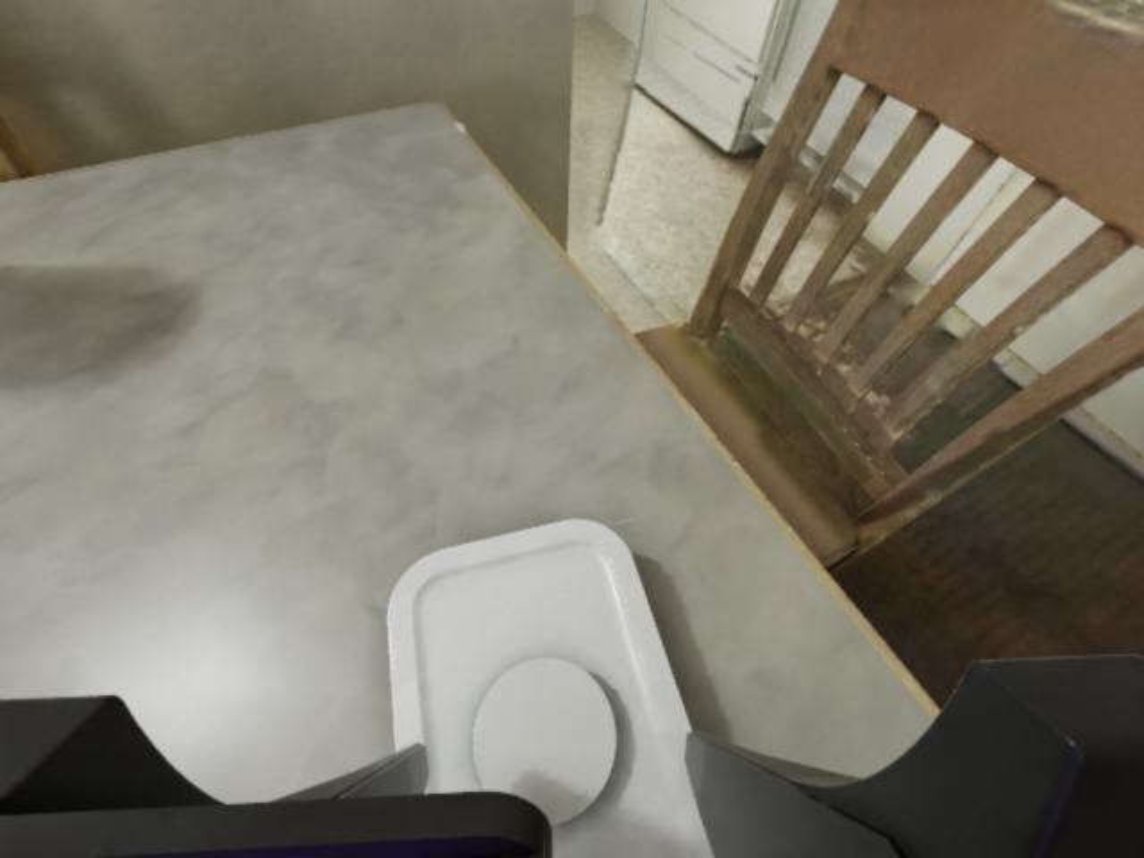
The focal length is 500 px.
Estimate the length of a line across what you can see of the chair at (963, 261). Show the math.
Real size ≈ 41.7 cm
Opposite edges: (805, 68), (1081, 405)
Size in pixels = √((1081 - 805)² + (405 - 68)²) = 436 px
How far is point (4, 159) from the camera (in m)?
0.427
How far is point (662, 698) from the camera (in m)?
0.189
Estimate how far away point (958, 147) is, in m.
1.345
